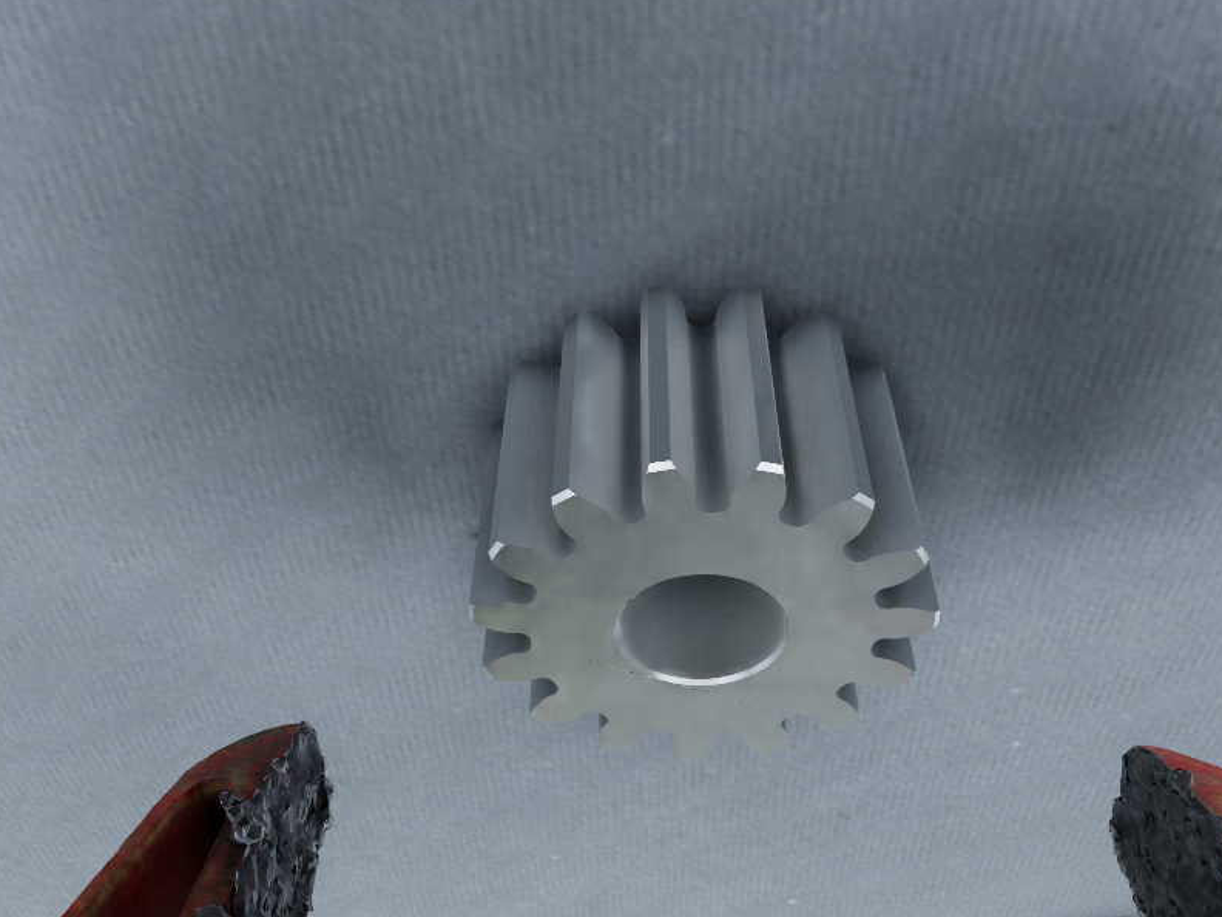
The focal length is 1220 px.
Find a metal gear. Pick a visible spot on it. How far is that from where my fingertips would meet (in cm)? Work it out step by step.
Where the fingertips would meet: at (721, 807), depth ~ 10.1 cm
Metal gear: at (653, 568), depth ~ 10.5 cm
Forward = object depth - fingertip depth = 10.5 - 10.1 = 0.4 cm
Right of the fingertips ~ -0.5 cm
Down from the fingertips ~ -1.9 cm
Total distance = sqrt(forward**2 + right**2 + down**2) = sqrt(0.4**2 + (-0.5)**2 + (-1.9)**2) = 2.0 cm
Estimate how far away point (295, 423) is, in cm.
12.8
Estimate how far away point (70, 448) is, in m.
0.131
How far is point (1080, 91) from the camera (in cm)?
10.1
